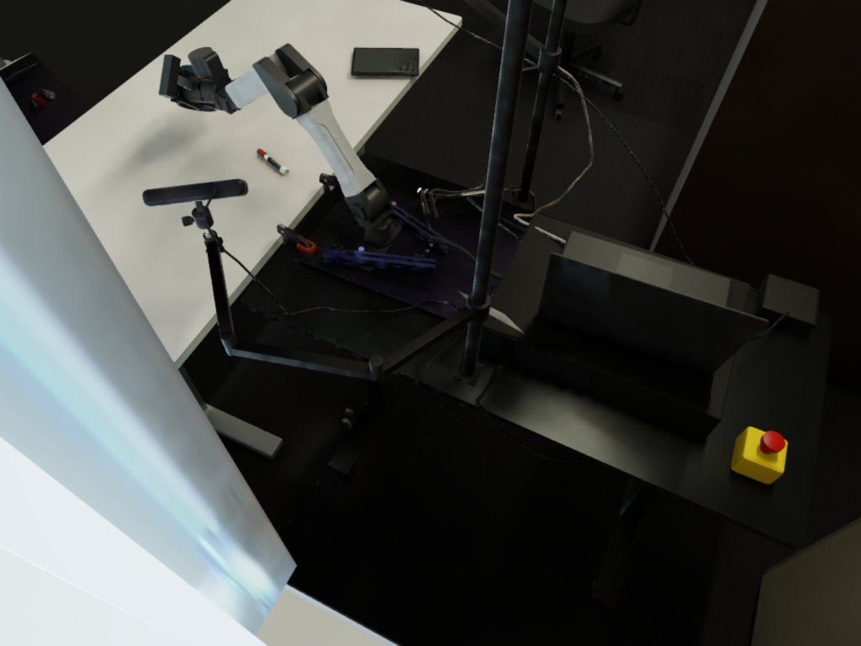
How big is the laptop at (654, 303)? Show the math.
Physical size ~ 34.9 cm
Edges: (547, 267), (752, 337)
Size in the image = sqrt((752 - 547)**2 + (337 - 267)**2) = 217 px
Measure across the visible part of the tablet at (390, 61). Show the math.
Physical size ~ 20.5 cm
Edges: (352, 61), (419, 62)
Size in the image = sqrt((419 - 352)**2 + (62 - 61)**2) = 67 px
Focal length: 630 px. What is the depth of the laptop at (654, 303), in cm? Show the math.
Distance = focal length * physical size / size in the image = 630 * 34.9 / 217 = 101.3 cm
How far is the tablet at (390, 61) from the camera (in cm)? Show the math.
Distance = focal length * physical size / size in the image = 630 * 20.5 / 67 = 192.8 cm
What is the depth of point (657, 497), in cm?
168.2
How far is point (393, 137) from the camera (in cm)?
303.2
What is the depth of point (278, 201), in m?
1.584
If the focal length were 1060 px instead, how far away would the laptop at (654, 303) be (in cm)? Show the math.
Distance = focal length * physical size / size in the image = 1060 * 34.9 / 217 = 170.5 cm
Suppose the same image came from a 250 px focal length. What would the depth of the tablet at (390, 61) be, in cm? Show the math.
Distance = focal length * physical size / size in the image = 250 * 20.5 / 67 = 76.5 cm
